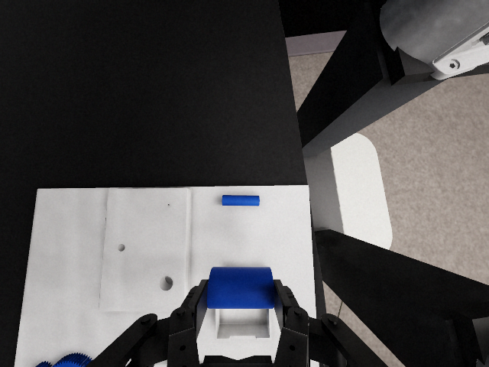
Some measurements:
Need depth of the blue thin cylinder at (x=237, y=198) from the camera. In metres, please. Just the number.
0.194
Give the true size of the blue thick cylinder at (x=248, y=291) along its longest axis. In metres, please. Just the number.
0.057
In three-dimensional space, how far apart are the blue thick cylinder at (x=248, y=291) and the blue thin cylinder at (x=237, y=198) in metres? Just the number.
0.100
